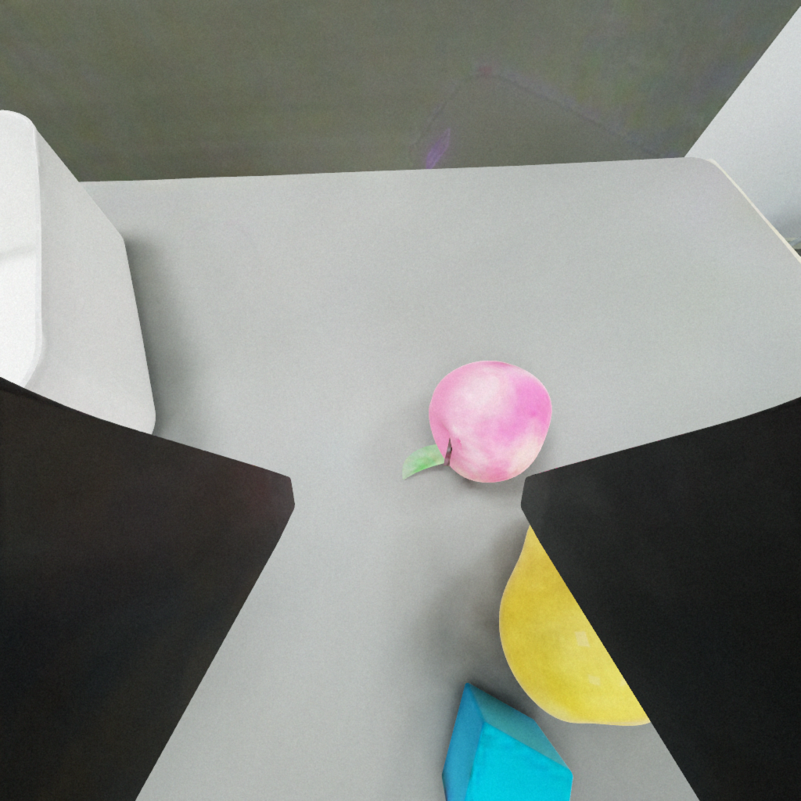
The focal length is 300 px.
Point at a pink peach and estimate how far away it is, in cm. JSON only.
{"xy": [471, 432], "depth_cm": 15.2}
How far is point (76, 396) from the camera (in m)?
0.153
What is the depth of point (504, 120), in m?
0.443
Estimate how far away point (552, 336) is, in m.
0.253
